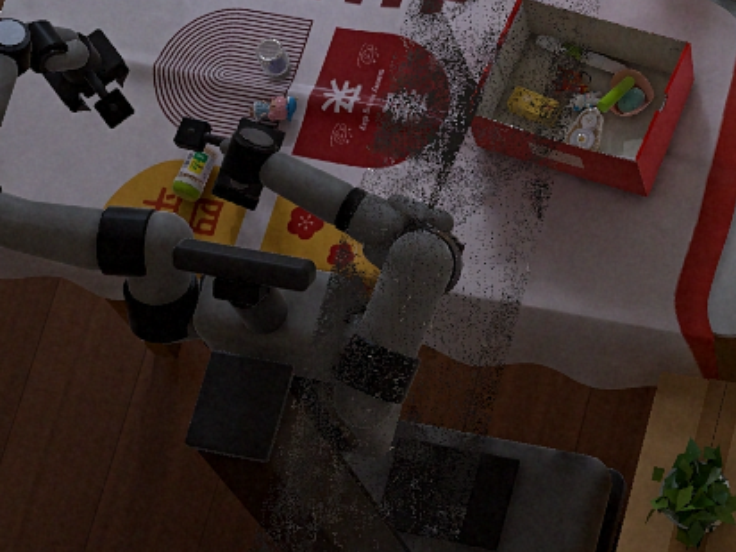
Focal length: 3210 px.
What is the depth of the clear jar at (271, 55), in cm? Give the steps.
Real span ≈ 5.6 cm
Opposite edges: (264, 41), (281, 74)
Span in the image = sqrt((281 - 264)^2 + (74 - 41)^2) = 37 px
Distance from the camera = focal length * real span / span in the image = 3210 * 5.6 / 37 = 485.8 cm
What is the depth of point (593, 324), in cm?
444.5
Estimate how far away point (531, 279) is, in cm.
447.8
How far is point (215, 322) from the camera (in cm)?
403.3
